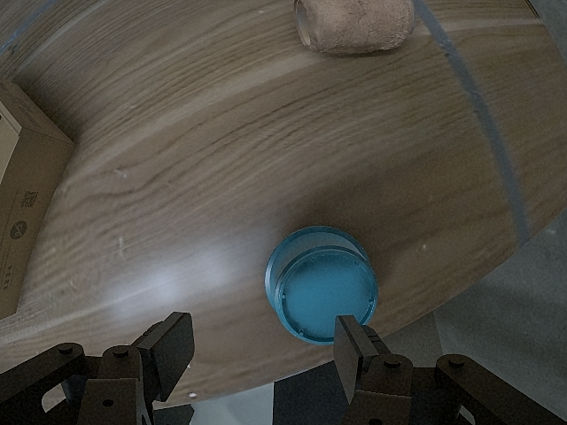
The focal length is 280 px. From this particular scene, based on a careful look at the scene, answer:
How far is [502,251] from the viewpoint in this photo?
189mm

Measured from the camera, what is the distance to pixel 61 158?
172 millimetres

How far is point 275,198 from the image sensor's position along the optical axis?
187 mm

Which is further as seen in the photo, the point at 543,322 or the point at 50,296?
the point at 543,322

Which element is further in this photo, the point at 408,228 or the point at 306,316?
the point at 408,228

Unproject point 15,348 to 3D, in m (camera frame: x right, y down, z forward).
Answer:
(-0.321, 0.163, 0.188)

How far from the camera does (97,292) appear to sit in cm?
18.8

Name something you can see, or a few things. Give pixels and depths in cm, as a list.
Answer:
- blue cup (326, 282): 14.7 cm

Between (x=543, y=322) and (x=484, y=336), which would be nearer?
(x=543, y=322)

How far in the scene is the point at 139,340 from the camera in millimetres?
83

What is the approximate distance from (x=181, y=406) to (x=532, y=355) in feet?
3.232

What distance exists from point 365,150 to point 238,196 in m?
0.094

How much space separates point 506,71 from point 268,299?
30.7cm

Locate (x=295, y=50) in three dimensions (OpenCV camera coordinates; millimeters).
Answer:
(9, -122, 184)

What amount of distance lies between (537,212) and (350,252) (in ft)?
0.710

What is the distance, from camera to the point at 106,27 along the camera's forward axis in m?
0.182

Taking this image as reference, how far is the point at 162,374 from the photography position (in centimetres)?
7.5

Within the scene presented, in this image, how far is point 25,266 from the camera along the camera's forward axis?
18.2 cm
